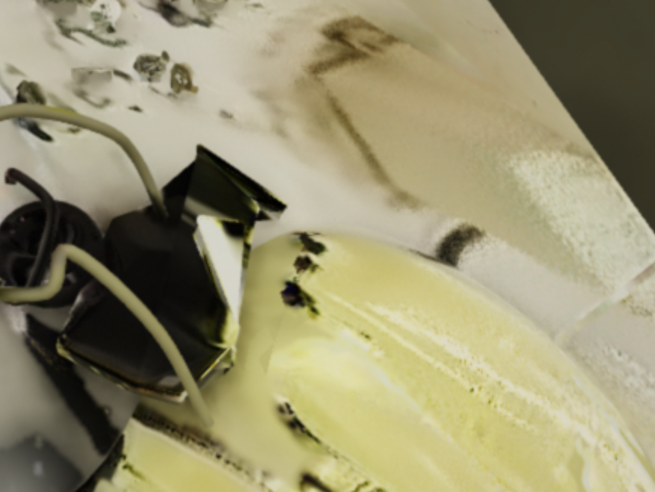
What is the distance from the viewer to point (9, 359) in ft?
0.896

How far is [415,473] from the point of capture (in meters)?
0.276

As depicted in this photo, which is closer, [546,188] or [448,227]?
[448,227]

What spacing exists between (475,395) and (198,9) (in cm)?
26.8

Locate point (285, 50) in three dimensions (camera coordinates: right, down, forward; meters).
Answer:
(-0.027, -0.116, 0.401)

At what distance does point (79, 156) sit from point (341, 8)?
0.200m

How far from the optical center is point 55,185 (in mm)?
314

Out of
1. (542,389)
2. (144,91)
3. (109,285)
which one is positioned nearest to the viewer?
(109,285)

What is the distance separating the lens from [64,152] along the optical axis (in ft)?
1.060

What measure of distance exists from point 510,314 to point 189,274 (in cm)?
18.3

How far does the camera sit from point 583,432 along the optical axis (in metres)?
0.332

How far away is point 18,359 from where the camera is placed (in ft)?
0.901

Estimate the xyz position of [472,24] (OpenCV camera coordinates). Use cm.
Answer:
(9.6, -14.7, 46.8)

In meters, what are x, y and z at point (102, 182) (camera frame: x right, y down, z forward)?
(-0.116, -0.032, 0.324)

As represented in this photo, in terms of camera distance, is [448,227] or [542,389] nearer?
[542,389]

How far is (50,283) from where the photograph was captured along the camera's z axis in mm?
182

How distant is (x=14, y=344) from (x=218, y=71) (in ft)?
0.631

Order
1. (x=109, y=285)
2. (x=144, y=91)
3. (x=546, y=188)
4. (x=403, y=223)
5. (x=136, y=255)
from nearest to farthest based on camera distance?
(x=109, y=285)
(x=136, y=255)
(x=144, y=91)
(x=403, y=223)
(x=546, y=188)

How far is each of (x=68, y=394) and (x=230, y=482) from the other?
0.284 feet

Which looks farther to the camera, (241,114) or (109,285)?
(241,114)

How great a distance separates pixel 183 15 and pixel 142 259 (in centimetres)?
16.6

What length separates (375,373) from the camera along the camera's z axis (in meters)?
0.297

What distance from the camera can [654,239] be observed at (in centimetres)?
44.7
